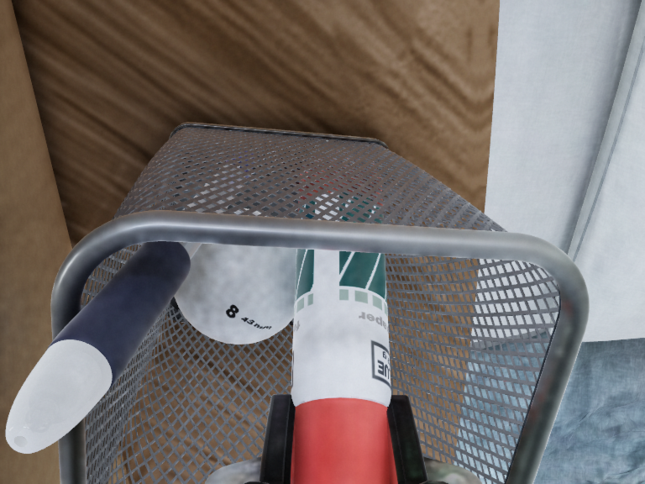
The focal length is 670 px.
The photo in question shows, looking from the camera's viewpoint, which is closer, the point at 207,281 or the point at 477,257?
the point at 477,257

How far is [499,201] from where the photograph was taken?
625 mm

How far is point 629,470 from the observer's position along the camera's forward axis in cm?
97.5

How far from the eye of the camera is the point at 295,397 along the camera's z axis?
17.0cm

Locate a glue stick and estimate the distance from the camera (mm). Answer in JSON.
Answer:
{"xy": [325, 335], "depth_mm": 172}

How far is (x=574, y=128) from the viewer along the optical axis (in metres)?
0.61

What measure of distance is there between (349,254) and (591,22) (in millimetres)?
471

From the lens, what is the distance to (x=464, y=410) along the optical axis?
0.88 metres

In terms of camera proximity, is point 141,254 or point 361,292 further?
point 361,292

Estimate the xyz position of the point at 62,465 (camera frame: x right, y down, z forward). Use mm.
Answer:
(-49, 42, 125)

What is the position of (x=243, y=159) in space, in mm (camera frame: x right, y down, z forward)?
(-19, -20, 164)

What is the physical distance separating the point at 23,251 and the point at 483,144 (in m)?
0.15

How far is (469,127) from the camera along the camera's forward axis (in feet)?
0.75

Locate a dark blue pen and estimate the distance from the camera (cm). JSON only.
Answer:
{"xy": [93, 369], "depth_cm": 9.6}

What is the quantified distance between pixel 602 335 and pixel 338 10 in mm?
583

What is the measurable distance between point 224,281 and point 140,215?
0.274 ft

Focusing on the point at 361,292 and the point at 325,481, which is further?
the point at 361,292

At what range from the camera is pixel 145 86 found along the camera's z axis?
0.673 feet

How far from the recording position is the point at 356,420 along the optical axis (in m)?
0.16

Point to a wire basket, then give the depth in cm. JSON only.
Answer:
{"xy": [272, 157], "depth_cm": 17.1}
